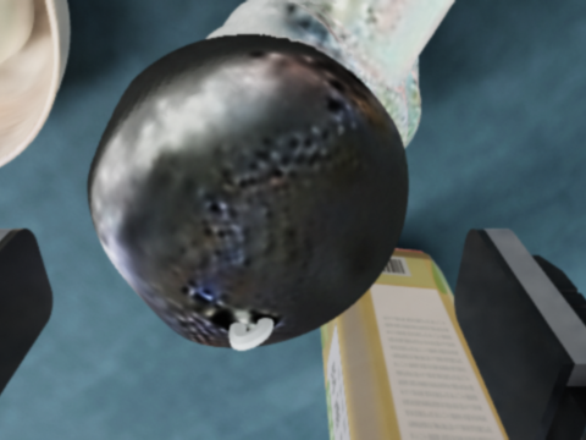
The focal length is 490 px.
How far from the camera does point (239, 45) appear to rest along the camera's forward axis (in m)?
0.111

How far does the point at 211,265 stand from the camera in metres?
0.106

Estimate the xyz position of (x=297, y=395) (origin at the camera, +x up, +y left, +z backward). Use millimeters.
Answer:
(-116, -3, -321)

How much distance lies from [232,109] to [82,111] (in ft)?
0.513

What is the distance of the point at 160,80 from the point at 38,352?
0.845 ft

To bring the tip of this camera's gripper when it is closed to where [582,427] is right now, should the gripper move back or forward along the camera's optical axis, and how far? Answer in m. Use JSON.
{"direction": "back", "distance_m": 0.045}

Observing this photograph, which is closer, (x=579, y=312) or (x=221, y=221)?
(x=579, y=312)

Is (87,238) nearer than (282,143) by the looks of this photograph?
No

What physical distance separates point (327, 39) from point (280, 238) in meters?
0.057

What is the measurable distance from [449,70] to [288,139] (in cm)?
14.8

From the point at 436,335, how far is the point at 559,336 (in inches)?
5.43

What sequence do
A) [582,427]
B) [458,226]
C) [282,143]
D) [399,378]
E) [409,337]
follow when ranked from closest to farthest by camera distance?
[582,427], [282,143], [399,378], [409,337], [458,226]

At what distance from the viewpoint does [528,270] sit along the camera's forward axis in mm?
80

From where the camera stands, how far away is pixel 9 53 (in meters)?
0.194

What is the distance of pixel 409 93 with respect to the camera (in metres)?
0.151

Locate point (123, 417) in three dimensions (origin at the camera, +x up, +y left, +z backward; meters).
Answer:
(-0.134, 0.115, -0.331)

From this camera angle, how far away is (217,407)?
1.071ft

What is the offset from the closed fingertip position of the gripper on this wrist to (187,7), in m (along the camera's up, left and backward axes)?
(0.097, 0.037, -0.102)

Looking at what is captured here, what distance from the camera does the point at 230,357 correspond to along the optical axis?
0.999ft

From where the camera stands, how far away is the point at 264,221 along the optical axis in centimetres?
10.3

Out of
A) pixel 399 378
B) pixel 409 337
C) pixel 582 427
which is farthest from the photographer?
pixel 409 337

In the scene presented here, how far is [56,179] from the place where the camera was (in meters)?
0.245

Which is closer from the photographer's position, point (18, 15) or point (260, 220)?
point (260, 220)

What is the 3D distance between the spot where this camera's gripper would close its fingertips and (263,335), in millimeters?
20

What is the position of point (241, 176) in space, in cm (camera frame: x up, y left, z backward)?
(0.9, 1.1, -10.1)

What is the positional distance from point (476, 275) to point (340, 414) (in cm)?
12.0

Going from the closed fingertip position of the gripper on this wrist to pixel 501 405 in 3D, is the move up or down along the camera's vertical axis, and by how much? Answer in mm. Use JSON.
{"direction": "down", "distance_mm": 24}
